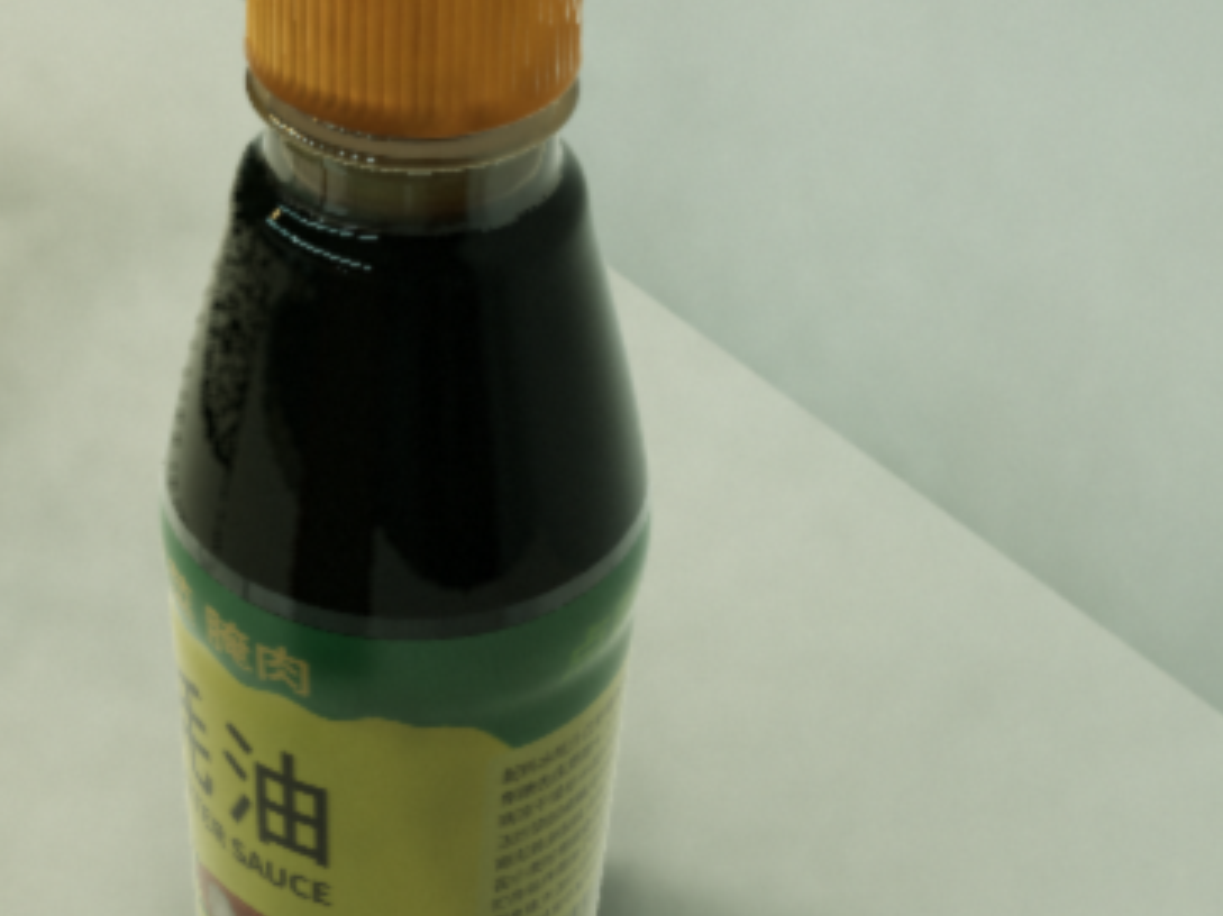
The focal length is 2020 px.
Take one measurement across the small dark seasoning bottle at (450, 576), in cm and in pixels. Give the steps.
Actual size ≈ 5.1 cm
Edge pixels: (165, 568), (639, 582)
Apparent size = √((639 - 165)² + (582 - 568)²) = 474 px
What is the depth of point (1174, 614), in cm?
32.6
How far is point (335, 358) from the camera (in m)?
0.193
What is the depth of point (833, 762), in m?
0.315
